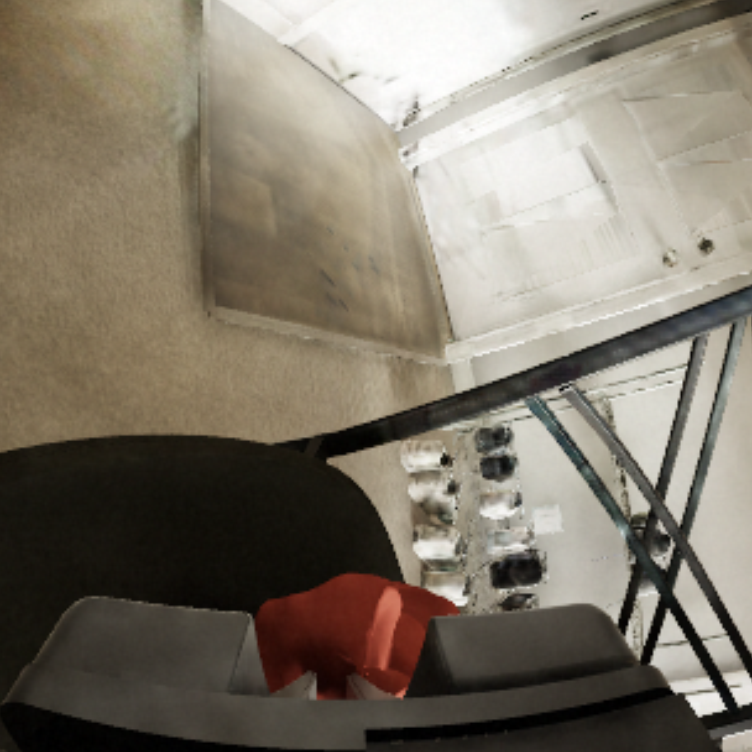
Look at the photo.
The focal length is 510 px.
The black chair at pixel <77, 518>: how far in front of the fingers, along the direction the hand points?
Approx. 10.1 centimetres.
How far do I need to slide sideways to line up with the black chair at pixel <77, 518>?
Probably 13.4 centimetres left.
